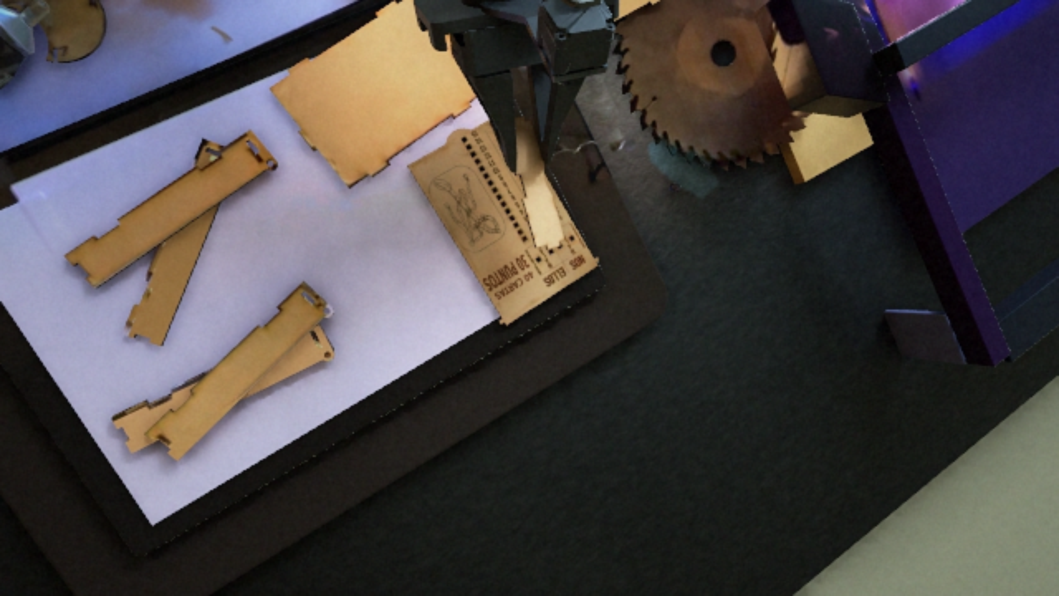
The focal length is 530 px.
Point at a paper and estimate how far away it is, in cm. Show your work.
Position in the image: (378, 234)
Edges: (186, 111), (359, 400)
Apparent size = √((359 − 186)² + (400 − 111)²) = 337 px
Physical size ≈ 21.8 cm
Distance = focal length × physical size / apparent size = 530 × 21.8 / 337 = 34.3 cm
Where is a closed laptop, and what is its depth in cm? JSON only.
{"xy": [154, 535], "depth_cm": 34.0}
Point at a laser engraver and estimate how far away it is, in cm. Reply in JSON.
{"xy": [849, 58], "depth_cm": 38.2}
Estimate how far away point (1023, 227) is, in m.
0.55
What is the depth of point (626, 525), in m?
0.45
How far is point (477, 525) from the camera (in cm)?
42.0
